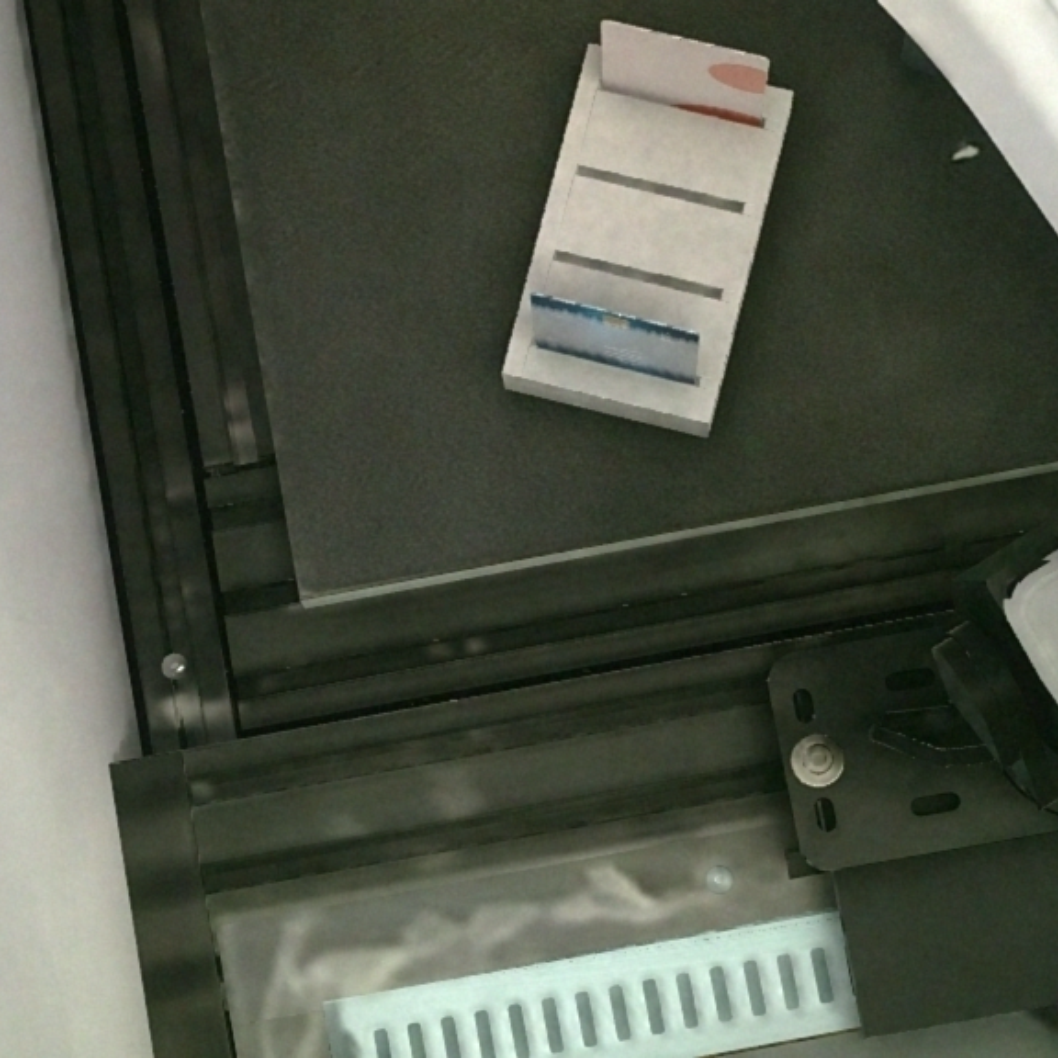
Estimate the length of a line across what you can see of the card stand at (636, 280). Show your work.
Actual span ≈ 10.5 cm
Edges: (603, 413), (680, 108)
Span in pixels = √((680 - 603)² + (413 - 108)²) = 315 px
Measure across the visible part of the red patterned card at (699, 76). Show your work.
Actual span ≈ 5.4 cm
Edges: (602, 54), (765, 92)
Span in pixels = √((765 - 602)² + (92 - 54)²) = 167 px
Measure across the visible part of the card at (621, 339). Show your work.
Actual span ≈ 5.4 cm
Edges: (532, 318), (697, 358)
Span in pixels = √((697 - 532)² + (358 - 318)²) = 170 px
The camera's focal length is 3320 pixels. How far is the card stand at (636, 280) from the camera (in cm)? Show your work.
Distance = focal length · actual span / span in pixels = 3320 · 10.5 / 315 = 110.7 cm
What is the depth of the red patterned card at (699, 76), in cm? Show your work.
Distance = focal length · actual span / span in pixels = 3320 · 5.4 / 167 = 107.4 cm
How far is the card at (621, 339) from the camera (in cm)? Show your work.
Distance = focal length · actual span / span in pixels = 3320 · 5.4 / 170 = 105.5 cm
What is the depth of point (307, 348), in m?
1.119
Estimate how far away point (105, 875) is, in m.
1.042
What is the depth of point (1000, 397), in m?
1.105
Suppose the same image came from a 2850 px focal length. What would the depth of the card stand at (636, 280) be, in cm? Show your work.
Distance = focal length · actual span / span in pixels = 2850 · 10.5 / 315 = 95.0 cm
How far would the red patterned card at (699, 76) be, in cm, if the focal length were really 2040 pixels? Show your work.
Distance = focal length · actual span / span in pixels = 2040 · 5.4 / 167 = 66.0 cm
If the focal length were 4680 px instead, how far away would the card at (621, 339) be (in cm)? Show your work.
Distance = focal length · actual span / span in pixels = 4680 · 5.4 / 170 = 148.7 cm
